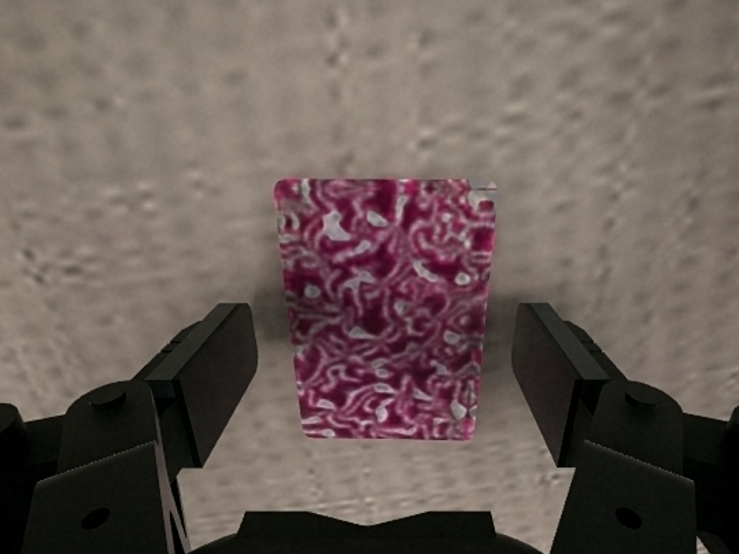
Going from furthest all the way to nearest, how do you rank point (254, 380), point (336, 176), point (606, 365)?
1. point (254, 380)
2. point (336, 176)
3. point (606, 365)

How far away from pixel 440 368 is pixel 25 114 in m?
0.127

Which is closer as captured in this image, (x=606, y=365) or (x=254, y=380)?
(x=606, y=365)

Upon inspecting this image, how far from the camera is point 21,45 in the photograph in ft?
0.329

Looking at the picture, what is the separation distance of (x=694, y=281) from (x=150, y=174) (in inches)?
6.04

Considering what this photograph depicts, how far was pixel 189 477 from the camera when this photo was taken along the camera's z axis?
151mm

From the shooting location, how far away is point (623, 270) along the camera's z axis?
4.37 inches

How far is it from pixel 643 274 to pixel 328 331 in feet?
0.307

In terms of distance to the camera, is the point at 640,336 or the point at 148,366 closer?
the point at 148,366

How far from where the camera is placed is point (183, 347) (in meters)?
0.088

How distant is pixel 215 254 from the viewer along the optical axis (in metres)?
0.117

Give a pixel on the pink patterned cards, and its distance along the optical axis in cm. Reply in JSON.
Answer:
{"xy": [422, 257], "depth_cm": 11.1}

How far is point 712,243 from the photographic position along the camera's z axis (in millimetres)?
106

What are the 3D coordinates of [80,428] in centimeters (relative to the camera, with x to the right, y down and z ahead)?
(-4.4, 2.3, 6.4)

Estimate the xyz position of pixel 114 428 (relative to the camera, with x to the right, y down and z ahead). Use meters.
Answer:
(-0.039, 0.023, 0.064)

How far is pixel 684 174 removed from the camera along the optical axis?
0.329 ft

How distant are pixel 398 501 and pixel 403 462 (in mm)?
20

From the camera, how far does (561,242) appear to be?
0.358ft
